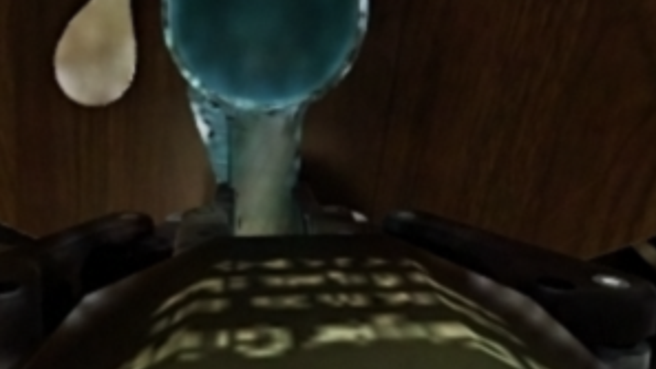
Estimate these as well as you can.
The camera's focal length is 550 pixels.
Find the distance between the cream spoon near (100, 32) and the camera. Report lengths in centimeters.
Depth: 24.2cm.
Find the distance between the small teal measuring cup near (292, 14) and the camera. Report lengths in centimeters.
Depth: 19.0cm.
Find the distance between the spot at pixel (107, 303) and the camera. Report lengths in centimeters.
Depth: 5.0cm.
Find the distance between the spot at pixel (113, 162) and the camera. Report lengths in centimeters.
Depth: 27.3cm.
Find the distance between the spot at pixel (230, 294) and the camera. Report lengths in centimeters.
Depth: 4.2cm.
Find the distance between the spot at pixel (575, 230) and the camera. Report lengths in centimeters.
Depth: 32.8cm.
